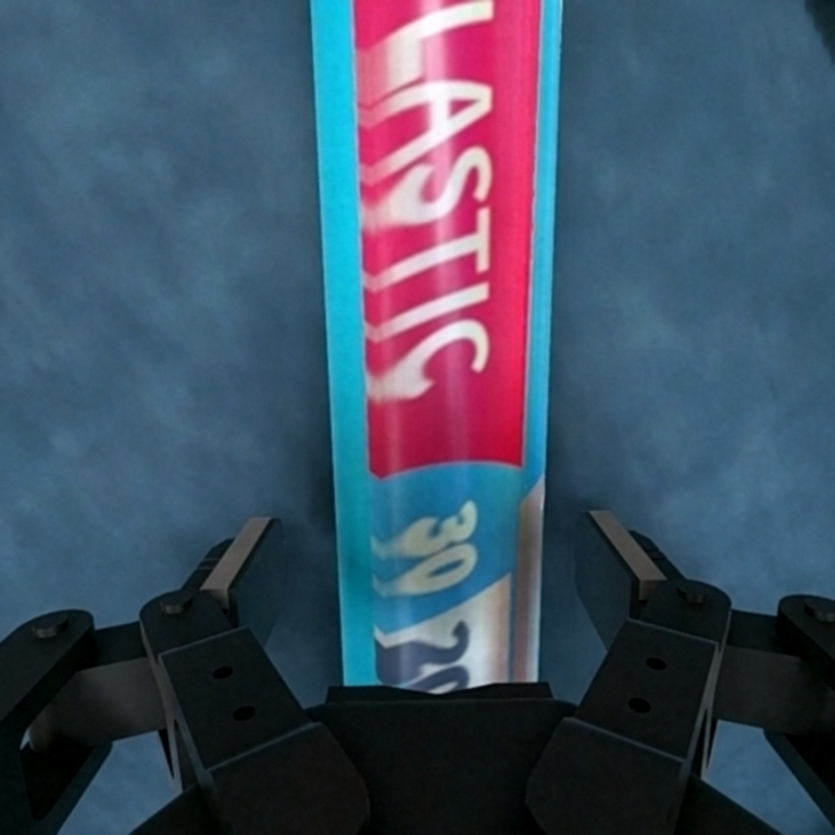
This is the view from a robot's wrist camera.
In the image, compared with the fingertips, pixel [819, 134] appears higher.
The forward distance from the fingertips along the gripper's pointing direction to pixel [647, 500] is 1.1cm.
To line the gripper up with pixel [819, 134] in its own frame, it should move 8.9cm to the right and 9.8cm up.
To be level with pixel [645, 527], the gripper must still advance 1.1cm.
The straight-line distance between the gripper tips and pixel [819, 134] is 13.3cm.
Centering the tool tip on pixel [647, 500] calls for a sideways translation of 5.7cm to the right.
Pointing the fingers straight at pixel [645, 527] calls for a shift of 5.8cm to the right and 0.1cm up.
